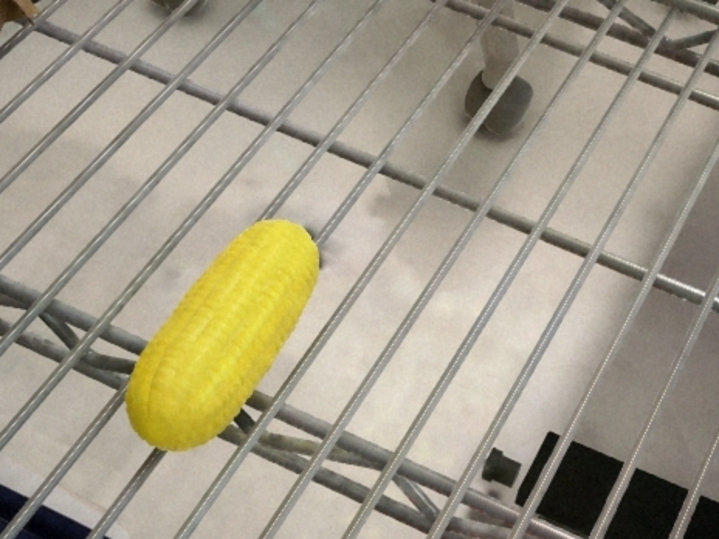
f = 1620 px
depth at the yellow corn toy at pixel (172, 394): 17 inches.
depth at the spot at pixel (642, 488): 51 inches.
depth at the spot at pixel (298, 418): 19 inches.
